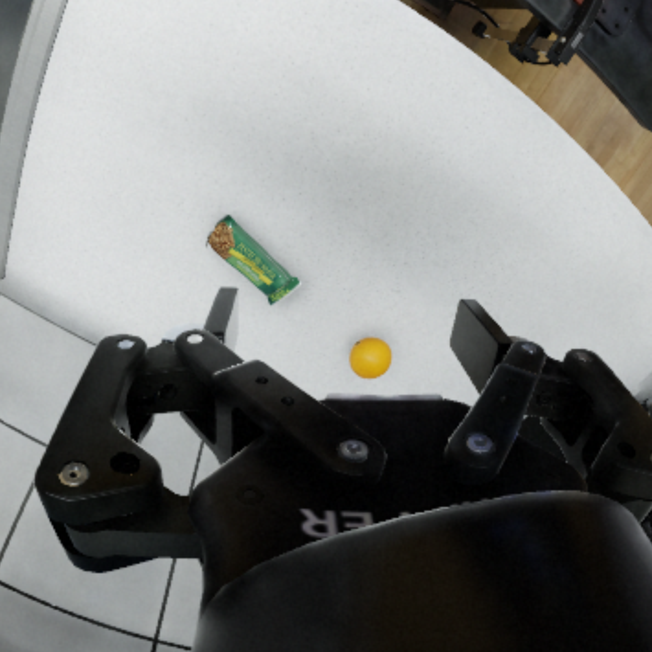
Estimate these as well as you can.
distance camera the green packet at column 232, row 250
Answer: Maybe 0.479 meters.
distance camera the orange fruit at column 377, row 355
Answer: Maybe 0.566 meters.
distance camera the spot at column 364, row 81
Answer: Maybe 0.378 meters.
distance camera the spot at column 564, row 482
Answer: Maybe 0.078 meters.
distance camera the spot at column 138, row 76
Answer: Maybe 0.359 meters.
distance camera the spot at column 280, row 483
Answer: Maybe 0.076 meters.
